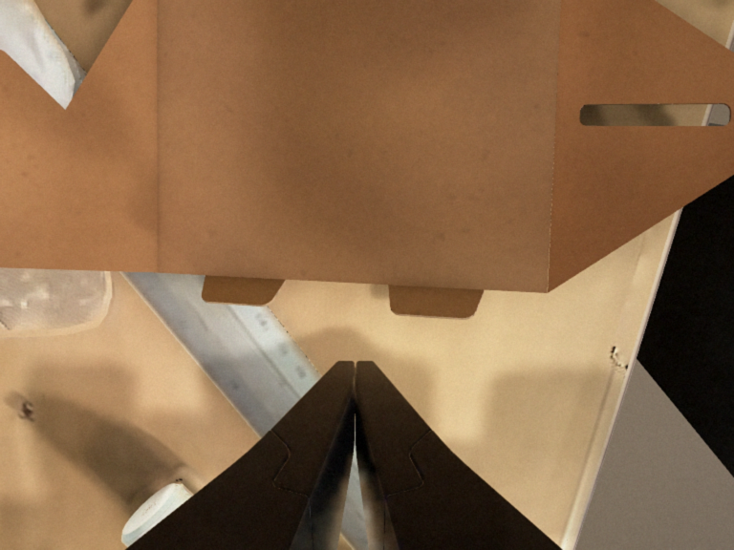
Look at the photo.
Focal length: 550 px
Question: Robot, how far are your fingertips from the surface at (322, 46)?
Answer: About 3.2 in

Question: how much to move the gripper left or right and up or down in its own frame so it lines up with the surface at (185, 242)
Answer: Left: 1.8 in / up: 0.6 in

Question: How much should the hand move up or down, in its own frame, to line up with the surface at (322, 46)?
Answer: Up: 2.5 in

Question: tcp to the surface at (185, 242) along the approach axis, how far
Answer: About 1.3 in

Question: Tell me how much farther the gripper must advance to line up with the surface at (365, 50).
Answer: About 1.8 in

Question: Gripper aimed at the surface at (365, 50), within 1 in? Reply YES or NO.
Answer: NO

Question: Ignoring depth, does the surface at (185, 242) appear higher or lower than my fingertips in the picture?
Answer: Higher

